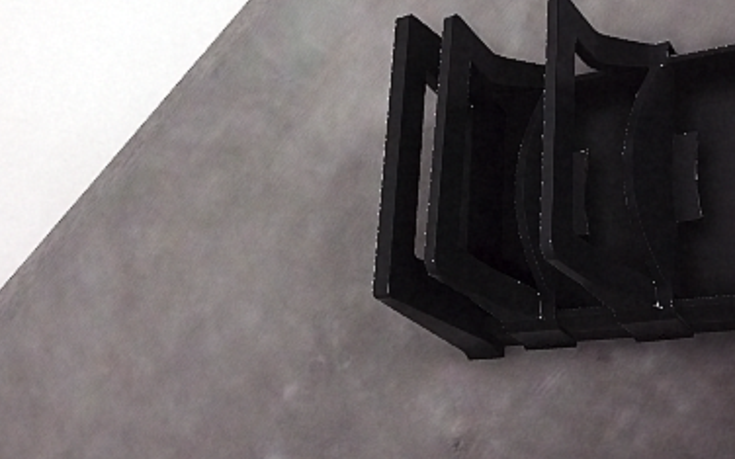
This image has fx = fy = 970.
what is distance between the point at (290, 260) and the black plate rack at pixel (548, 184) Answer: around 18.2 centimetres
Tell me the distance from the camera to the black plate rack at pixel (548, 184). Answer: around 31.1 centimetres
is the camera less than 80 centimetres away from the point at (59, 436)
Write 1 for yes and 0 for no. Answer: 1
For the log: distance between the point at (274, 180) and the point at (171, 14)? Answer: around 12.1 centimetres
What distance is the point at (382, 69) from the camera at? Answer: around 48.0 centimetres
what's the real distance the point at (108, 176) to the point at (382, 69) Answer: around 17.9 centimetres
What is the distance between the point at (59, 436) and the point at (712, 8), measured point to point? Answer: around 37.1 centimetres
